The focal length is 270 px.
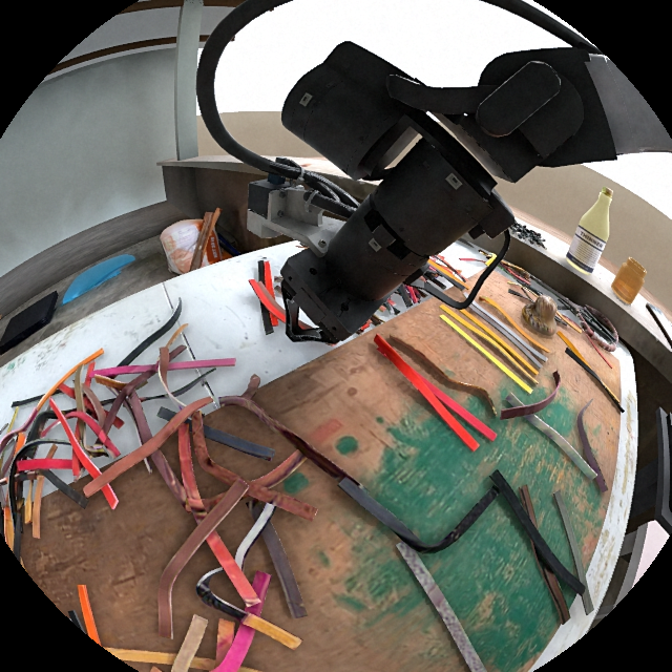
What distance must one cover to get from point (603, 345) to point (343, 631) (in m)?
0.513

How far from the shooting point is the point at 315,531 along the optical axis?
13.4 centimetres

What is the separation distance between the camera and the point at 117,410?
16.4cm

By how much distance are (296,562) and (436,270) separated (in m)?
0.348

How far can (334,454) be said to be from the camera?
175mm

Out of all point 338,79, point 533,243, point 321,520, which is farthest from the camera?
point 533,243

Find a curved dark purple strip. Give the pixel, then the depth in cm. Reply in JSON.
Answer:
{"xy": [589, 455], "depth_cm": 16.0}

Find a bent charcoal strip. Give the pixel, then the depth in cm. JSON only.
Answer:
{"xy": [380, 510], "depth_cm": 14.0}

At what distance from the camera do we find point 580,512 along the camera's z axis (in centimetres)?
12.4

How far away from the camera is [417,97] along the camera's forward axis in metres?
0.078

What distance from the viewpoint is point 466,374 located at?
0.240 meters

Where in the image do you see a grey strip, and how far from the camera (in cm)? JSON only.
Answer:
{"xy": [557, 497], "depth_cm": 13.8}

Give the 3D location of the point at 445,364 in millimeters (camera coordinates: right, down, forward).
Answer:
(108, 28, 247)

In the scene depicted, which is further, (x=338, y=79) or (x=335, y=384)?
(x=335, y=384)

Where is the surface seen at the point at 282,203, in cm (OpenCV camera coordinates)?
(-4.2, -10.4, 19.1)

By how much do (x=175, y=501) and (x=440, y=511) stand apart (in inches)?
7.00

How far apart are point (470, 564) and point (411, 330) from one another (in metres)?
0.229

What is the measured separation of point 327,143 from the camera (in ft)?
0.386

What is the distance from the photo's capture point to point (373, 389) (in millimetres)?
221

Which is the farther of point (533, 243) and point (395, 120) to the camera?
point (533, 243)
